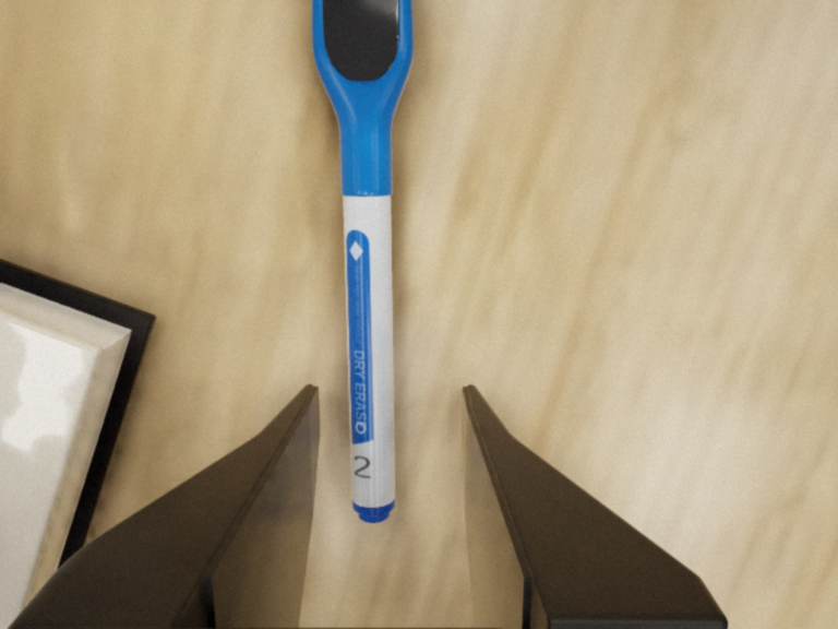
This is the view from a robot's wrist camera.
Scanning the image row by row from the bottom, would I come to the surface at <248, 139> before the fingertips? no
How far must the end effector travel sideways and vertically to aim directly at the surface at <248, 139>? left by 1.2 inches and up by 2.3 inches
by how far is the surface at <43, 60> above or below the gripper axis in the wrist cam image up by 2.9 inches
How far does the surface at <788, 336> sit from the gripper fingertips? 3.6 inches
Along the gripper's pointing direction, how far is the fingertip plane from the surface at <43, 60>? 0.3 inches
